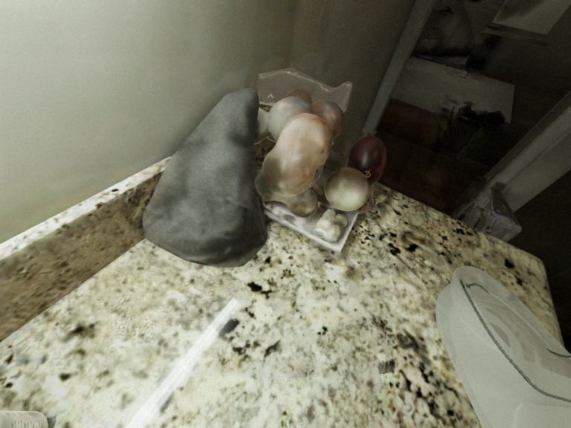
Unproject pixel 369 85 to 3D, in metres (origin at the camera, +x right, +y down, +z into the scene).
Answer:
(0.471, -0.716, 1.276)

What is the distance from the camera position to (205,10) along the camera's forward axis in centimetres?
30.1

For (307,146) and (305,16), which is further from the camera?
(305,16)

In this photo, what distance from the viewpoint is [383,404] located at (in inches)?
10.75

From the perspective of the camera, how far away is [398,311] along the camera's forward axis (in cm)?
35.1

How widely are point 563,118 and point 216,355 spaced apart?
1877mm

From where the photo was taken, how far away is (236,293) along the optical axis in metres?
0.337

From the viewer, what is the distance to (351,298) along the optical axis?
35.5 cm

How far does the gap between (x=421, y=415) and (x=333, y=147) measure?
1157mm

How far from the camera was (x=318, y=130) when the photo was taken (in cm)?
33.4

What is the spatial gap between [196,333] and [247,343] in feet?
0.220

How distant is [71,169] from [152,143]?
0.327 feet

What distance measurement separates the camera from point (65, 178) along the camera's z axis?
0.259 metres

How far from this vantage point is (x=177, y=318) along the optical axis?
1.003 feet

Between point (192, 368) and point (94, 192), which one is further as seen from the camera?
point (94, 192)

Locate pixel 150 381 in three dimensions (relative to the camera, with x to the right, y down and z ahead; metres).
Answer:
(-0.153, 0.191, 0.260)

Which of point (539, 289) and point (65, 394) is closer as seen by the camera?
point (65, 394)
